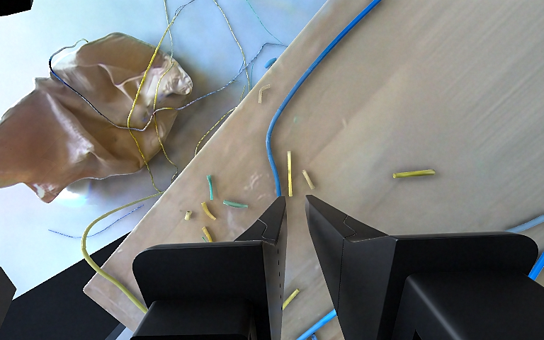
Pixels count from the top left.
**Question:** With depth held fixed, what translation aligns the gripper with the spot at column 452, row 33? Report lengths in mm.
**Answer:** 110 mm right, 104 mm up

**Question:** How far ahead along the tool axis is the pale blue wire offcut at pixel column 532, row 222 from the TCP? Report lengths in mm.
**Answer:** Roughly 22 mm

**Question:** The gripper needs to line up with the spot at column 542, row 239; what side-to-side move does that take? Report lengths in mm.
**Answer:** 198 mm right

**Question:** How much reach is still needed along the approach axis to get level with the blue wire offcut at pixel column 317, row 326? Report lengths in mm.
**Answer:** Roughly 8 mm

**Question:** How much more must the gripper move forward for its fingers to be level with the spot at column 452, row 33? Report lengths in mm.
**Answer:** Roughly 54 mm

